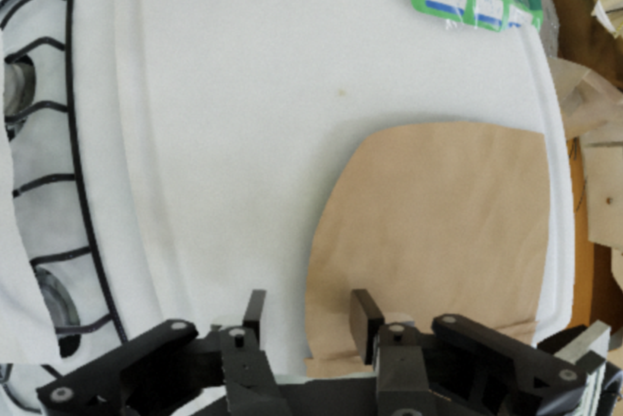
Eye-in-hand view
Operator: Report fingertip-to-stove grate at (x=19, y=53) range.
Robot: 0.292 m
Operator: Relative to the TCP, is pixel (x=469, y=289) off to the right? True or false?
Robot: True
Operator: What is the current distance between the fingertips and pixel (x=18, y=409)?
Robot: 0.404 m
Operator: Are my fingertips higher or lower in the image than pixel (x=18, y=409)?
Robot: Higher
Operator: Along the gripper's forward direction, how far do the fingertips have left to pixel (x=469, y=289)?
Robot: 0.012 m
